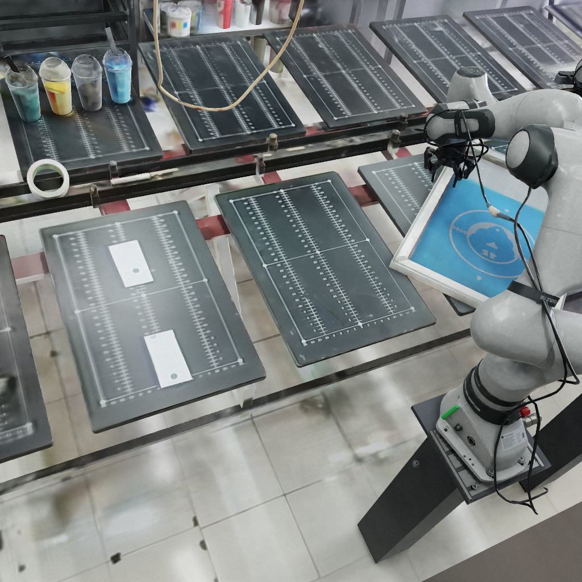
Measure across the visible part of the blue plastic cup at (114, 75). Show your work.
Actual span ~ 7.8 cm
Edge pixels: (106, 78), (131, 72)
Span in the image = sqrt((131 - 106)**2 + (78 - 72)**2) = 26 px
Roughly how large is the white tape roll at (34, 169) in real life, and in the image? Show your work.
Actual span ~ 10.6 cm
Edge pixels: (44, 159), (51, 198)
Span in the image = sqrt((51 - 44)**2 + (198 - 159)**2) = 40 px
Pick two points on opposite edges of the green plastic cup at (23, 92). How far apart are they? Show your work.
Actual span ~ 7.9 cm
Edge pixels: (13, 97), (37, 86)
Span in the image = sqrt((37 - 13)**2 + (97 - 86)**2) = 26 px
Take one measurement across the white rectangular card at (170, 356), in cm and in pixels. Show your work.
Actual span ~ 6.9 cm
Edge pixels: (152, 363), (181, 353)
Span in the image = sqrt((181 - 152)**2 + (363 - 353)**2) = 31 px
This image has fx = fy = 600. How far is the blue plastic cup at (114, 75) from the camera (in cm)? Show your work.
Distance = focal length * actual span / span in the image = 600 * 7.8 / 26 = 180.0 cm
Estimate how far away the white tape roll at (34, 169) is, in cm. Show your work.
Distance = focal length * actual span / span in the image = 600 * 10.6 / 40 = 159.0 cm
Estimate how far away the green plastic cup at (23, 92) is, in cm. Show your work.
Distance = focal length * actual span / span in the image = 600 * 7.9 / 26 = 182.3 cm
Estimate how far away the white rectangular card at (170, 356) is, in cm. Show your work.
Distance = focal length * actual span / span in the image = 600 * 6.9 / 31 = 133.5 cm
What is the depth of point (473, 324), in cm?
108.2
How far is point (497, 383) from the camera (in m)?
1.159
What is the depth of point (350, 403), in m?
2.300
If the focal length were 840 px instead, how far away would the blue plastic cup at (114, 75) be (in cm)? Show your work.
Distance = focal length * actual span / span in the image = 840 * 7.8 / 26 = 252.0 cm
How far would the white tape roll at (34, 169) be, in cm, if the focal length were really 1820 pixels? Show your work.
Distance = focal length * actual span / span in the image = 1820 * 10.6 / 40 = 482.3 cm
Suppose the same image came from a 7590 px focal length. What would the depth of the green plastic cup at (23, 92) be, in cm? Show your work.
Distance = focal length * actual span / span in the image = 7590 * 7.9 / 26 = 2306.2 cm
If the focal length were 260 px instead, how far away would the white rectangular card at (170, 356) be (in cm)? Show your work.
Distance = focal length * actual span / span in the image = 260 * 6.9 / 31 = 57.9 cm
